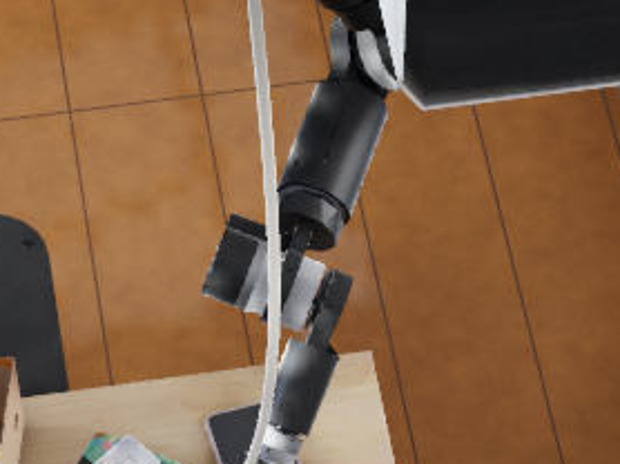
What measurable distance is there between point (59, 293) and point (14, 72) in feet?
1.297

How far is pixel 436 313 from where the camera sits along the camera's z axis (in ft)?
13.529

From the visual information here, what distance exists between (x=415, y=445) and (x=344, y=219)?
3.639 ft

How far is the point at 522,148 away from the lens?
4292mm

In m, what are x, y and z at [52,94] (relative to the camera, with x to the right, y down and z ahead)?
(-0.368, -0.196, 4.346)

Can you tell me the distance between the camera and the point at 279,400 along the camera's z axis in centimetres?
286.3

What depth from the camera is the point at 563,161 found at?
168.42 inches

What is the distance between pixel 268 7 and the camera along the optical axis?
4.444 meters

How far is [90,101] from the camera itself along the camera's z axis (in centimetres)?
433.9

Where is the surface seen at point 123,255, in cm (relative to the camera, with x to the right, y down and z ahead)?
(-25.6, 3.2, 418.0)

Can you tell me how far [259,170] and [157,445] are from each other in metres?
1.194

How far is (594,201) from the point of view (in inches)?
166.78

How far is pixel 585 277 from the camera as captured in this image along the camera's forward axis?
13.646 feet

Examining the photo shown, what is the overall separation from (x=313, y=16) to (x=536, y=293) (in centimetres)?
58.0

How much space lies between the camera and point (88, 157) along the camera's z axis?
4280 millimetres

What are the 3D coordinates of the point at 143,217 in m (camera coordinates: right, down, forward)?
(-0.231, -0.020, 4.218)
